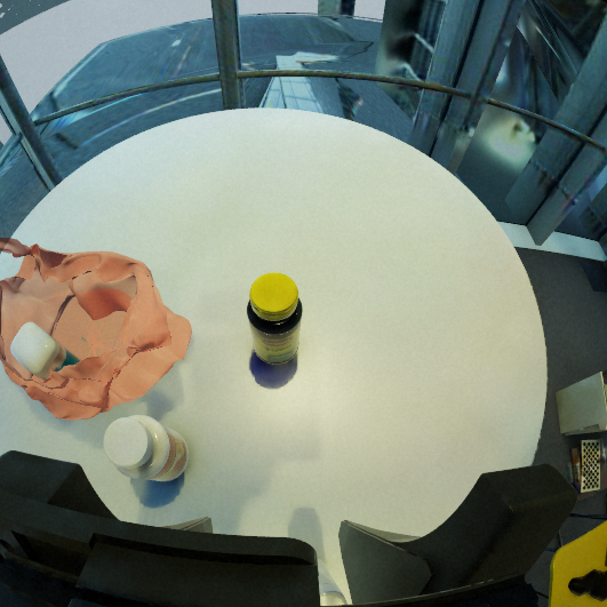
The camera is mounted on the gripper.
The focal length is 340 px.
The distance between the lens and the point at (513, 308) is 420mm.
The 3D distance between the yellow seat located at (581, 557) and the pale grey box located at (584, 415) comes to 994mm.
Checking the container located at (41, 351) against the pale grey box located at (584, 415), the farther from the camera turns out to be the pale grey box.
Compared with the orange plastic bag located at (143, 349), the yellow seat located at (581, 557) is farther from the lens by 237mm.
